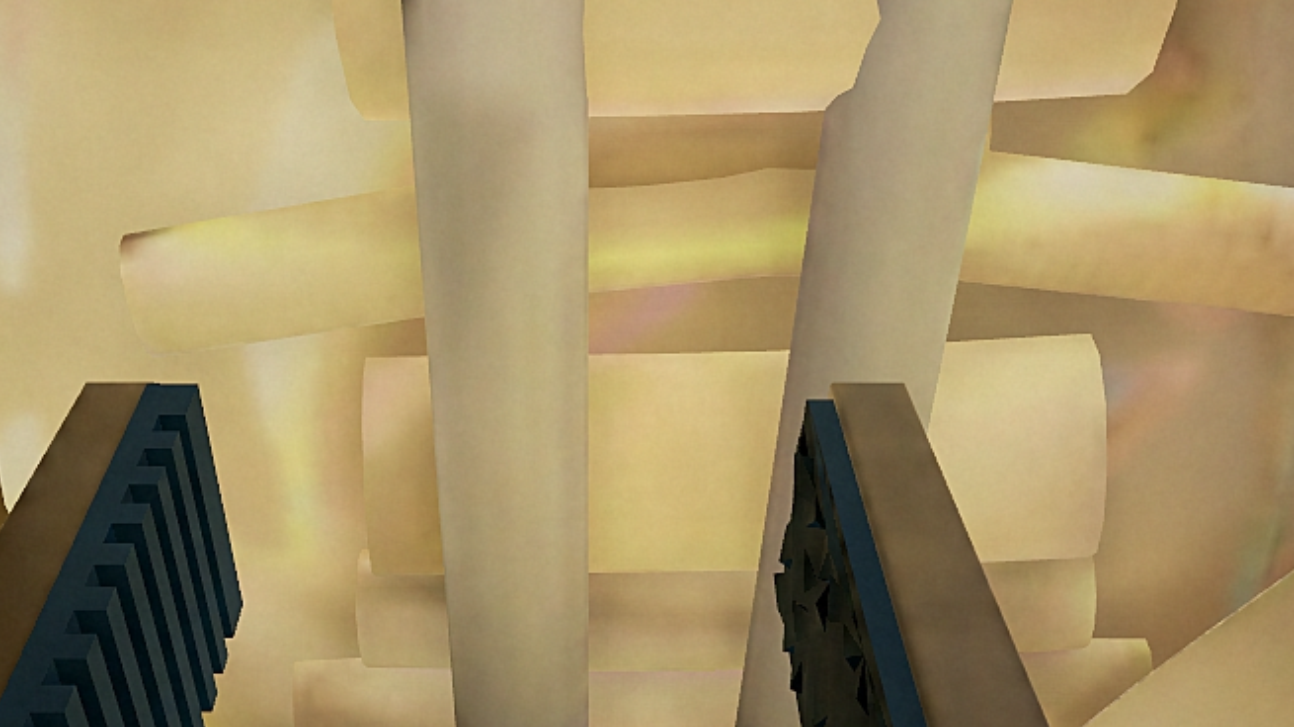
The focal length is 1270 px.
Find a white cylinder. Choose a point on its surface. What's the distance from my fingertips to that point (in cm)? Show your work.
Where the fingertips would meet: pixel (498, 502), depth ≈ 10.6 cm
White cylinder: pixel (506, 492), depth ≈ 13.6 cm
Ahead = object depth - fingertip depth = 13.6 - 10.6 = 3.0 cm
Right of the fingertips ≈ -0.1 cm
Down from the fingertips ≈ 0.2 cm
Straight-line distance = √(ahead² + right² + down²) = √(3.0² + (-0.1)² + 0.2²) = 3.0 cm
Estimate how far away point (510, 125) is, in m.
0.115
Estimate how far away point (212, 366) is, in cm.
16.8
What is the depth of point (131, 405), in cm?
9.7
